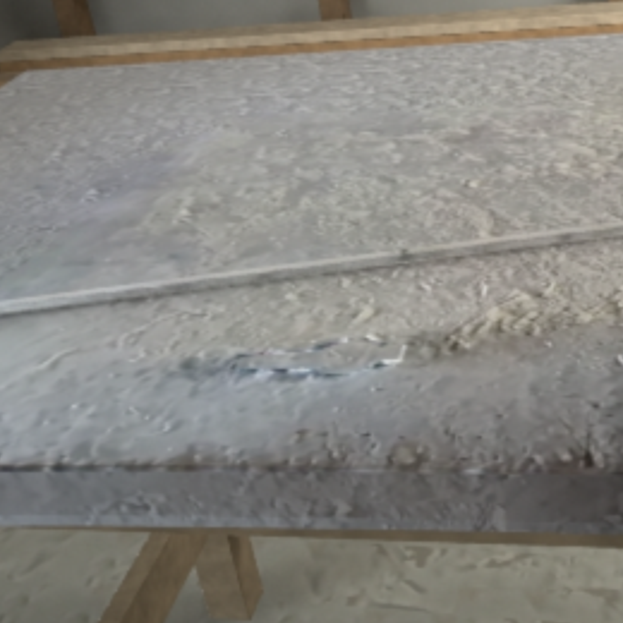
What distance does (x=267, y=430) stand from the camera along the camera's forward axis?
663 mm

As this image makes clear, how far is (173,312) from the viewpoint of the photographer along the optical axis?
0.818m

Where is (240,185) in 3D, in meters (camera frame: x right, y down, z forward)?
(-0.063, -0.115, 1.019)

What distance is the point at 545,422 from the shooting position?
0.619 m

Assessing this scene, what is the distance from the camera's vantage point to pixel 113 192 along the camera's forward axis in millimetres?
1053

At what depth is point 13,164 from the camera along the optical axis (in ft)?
3.837

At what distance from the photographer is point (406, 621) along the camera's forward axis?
1705 millimetres

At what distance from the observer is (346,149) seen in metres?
1.058

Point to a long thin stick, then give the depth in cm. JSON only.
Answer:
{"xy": [576, 231], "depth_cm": 81.0}

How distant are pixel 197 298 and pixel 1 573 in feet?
4.241

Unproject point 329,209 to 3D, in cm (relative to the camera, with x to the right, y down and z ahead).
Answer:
(1.7, -8.6, 93.8)

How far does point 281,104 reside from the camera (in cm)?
121.2
